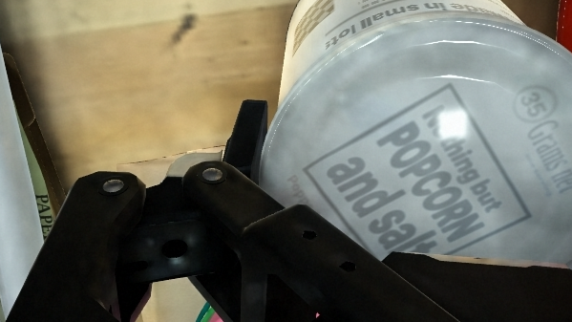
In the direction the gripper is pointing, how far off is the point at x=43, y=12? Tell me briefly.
Around 4.0 centimetres to go.

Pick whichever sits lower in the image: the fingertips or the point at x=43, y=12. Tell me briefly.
In the image, the fingertips appear lower than the point at x=43, y=12.

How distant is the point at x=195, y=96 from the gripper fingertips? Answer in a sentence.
The fingertips are 8.6 centimetres from the point at x=195, y=96.

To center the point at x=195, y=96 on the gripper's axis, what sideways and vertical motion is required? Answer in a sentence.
In the tool frame, pointing the fingers straight at the point at x=195, y=96 calls for a shift of 7.5 centimetres to the left and 1.3 centimetres down.

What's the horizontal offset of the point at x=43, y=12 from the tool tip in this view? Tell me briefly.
Probably 12.6 centimetres to the left.

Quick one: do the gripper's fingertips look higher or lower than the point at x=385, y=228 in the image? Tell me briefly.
In the image, the gripper's fingertips appear higher than the point at x=385, y=228.

